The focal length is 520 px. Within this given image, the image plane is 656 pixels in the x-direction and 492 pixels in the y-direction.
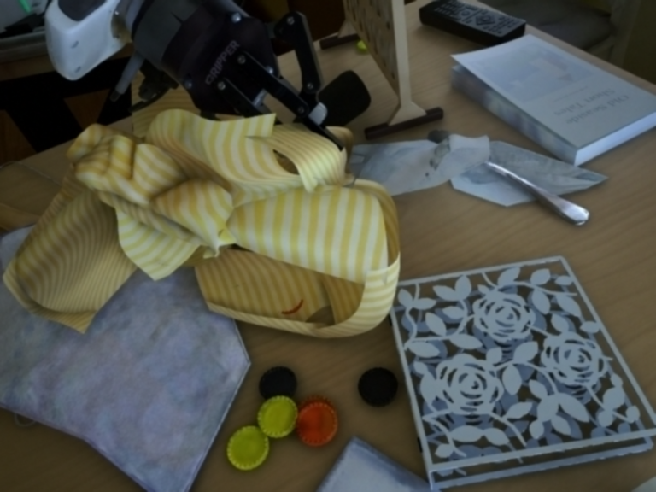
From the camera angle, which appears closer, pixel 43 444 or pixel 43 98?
pixel 43 444

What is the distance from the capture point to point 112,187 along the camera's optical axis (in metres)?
0.369

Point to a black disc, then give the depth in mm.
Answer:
[274,386], 432 mm

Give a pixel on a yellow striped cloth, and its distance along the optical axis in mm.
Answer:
(191,188), 385 mm

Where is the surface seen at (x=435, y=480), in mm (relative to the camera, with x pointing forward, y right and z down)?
(366, 75, 164)

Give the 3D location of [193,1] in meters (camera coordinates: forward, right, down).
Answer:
(0.371, -0.095, -0.173)

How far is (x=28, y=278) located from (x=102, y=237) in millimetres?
76

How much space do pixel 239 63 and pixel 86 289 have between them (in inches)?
8.81

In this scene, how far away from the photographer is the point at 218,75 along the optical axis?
1.324 feet

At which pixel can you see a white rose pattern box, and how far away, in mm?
(455, 432), 348 mm

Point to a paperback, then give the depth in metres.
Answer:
(596, 122), 0.552 metres

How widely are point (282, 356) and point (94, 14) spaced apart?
0.971 ft

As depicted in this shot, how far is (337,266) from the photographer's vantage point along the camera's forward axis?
1.244 feet

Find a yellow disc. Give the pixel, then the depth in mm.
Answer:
(278,410), 411 mm

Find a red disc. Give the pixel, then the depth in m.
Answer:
[321, 415], 0.402 m

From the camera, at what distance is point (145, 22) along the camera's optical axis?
1.220 ft

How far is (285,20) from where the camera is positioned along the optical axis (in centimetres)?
38.3

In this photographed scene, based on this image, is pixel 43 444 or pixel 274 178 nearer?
pixel 274 178

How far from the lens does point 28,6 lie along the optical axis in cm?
101.0

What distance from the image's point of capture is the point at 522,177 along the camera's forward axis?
54.7 centimetres

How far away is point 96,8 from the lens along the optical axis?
0.348 metres

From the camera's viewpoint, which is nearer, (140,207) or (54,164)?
(140,207)

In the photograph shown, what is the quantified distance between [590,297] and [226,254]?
1.063 ft
